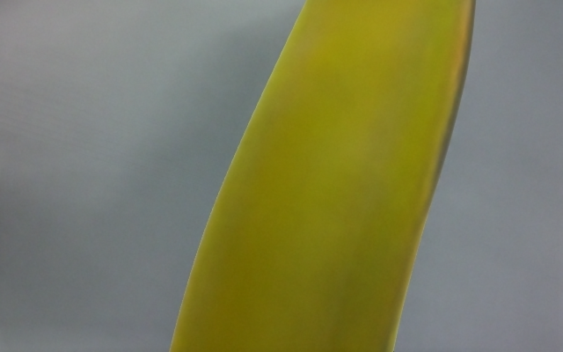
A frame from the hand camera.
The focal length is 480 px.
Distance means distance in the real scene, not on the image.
From the spot at 219,195 to the spot at 530,80 it is 15 cm.
A straight line from the spot at 411,11 to the spot at 183,345 would be 6 cm long.
The vector from the spot at 15,272 to the spot at 288,69 has a length of 15 cm.
The estimated depth of the spot at 15,272 from the camera is 18 cm.
